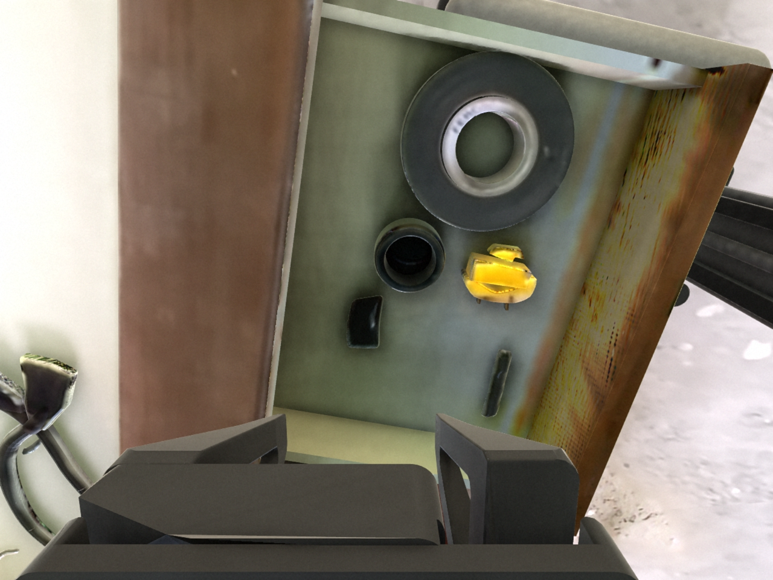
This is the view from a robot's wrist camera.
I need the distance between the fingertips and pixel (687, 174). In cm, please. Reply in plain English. Roughly 16.1 centimetres.
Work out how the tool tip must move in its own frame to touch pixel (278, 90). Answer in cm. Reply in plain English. Move 2.8 centimetres left, 12.2 centimetres up and 1.5 centimetres forward.
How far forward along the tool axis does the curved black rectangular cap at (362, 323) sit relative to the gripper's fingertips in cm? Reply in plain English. 8.1 centimetres.
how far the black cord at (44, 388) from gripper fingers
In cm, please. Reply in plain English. roughly 14.1 centimetres
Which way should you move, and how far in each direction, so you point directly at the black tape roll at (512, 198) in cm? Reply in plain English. Shift it 6.8 centimetres right and 8.3 centimetres up.
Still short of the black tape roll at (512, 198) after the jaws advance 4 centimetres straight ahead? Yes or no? yes
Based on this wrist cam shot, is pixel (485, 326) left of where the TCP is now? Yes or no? no
